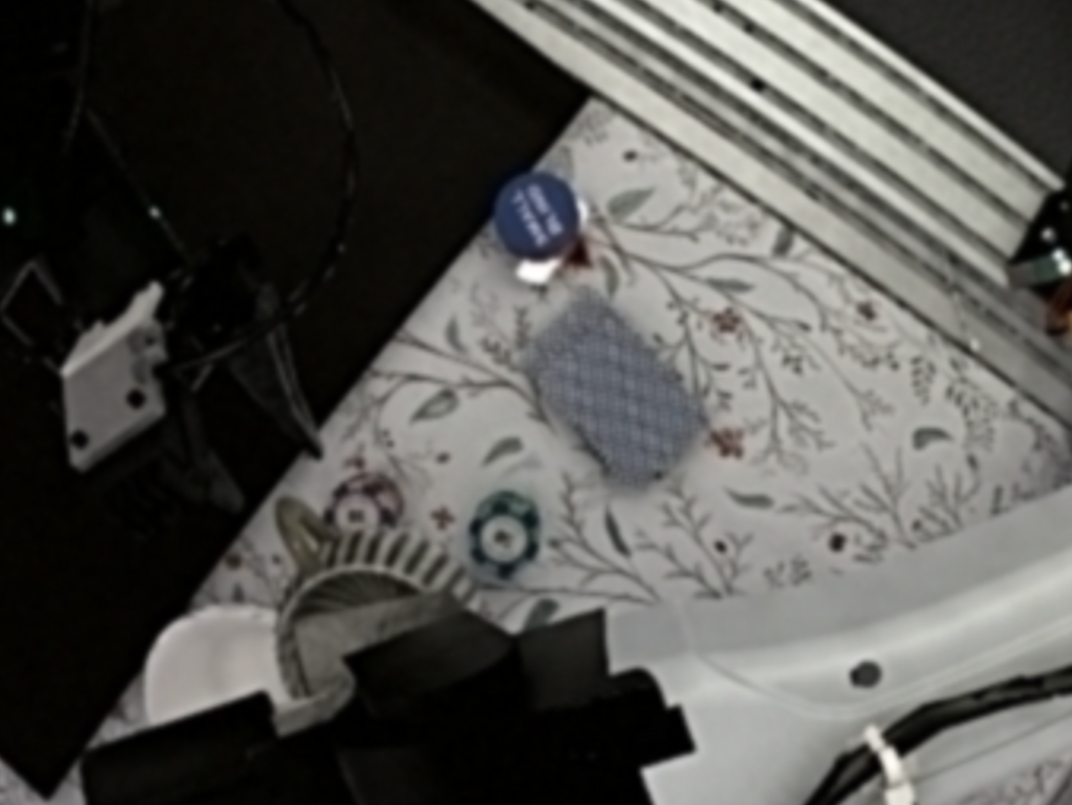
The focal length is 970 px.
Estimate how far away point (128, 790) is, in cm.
20.5
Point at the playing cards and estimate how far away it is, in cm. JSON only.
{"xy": [597, 381], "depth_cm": 57.7}
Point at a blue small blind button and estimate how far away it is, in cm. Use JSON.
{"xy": [534, 204], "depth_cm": 55.4}
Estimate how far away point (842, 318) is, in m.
0.607
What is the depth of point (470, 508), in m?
0.578
